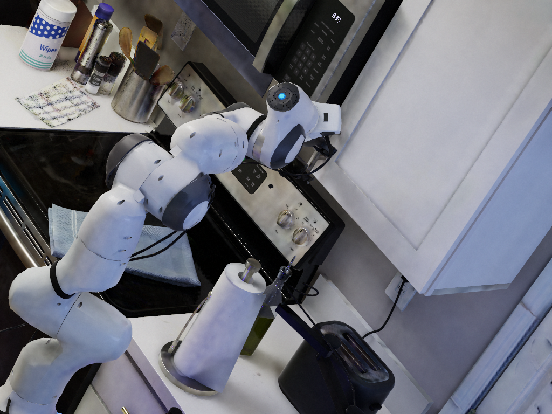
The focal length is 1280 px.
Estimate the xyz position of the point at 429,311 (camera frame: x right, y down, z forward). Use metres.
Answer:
(0.388, 0.263, 3.235)

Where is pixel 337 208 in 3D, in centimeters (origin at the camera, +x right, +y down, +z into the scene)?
(16.5, 0.5, 345.6)

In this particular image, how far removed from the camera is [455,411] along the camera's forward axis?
3160 millimetres

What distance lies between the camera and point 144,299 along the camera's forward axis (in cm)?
318.0

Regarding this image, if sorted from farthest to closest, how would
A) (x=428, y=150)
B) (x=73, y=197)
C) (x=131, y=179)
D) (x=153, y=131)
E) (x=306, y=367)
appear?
1. (x=153, y=131)
2. (x=73, y=197)
3. (x=306, y=367)
4. (x=428, y=150)
5. (x=131, y=179)

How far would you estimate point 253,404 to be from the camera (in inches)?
119.81

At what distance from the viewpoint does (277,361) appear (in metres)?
3.229

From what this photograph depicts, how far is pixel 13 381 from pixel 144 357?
1.651 feet

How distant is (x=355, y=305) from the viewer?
341.2 centimetres

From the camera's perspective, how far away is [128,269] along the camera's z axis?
322.2 cm

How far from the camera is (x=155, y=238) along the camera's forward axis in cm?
338.9

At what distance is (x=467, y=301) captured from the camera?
3152 mm

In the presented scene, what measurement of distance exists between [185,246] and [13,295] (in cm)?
99.2

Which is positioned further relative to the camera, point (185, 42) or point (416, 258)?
point (185, 42)

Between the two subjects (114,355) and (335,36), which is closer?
(114,355)

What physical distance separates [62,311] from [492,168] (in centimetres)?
93.9

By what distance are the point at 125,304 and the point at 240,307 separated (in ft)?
1.243
